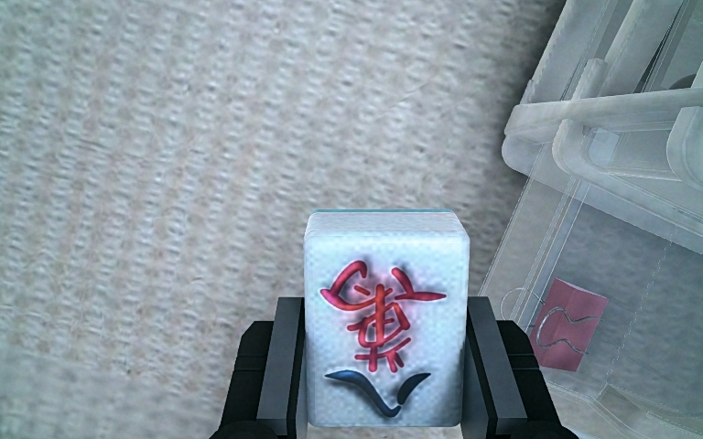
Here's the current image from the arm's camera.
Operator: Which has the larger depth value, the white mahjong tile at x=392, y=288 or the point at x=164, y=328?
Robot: the point at x=164, y=328
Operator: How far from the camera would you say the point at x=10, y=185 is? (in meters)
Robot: ~0.244 meters
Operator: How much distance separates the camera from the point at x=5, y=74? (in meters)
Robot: ~0.239 meters
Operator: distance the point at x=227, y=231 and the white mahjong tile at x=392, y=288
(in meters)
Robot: ~0.134 meters
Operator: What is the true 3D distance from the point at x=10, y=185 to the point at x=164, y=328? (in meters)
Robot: ~0.079 meters
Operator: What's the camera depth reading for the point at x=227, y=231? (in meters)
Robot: ~0.247 meters
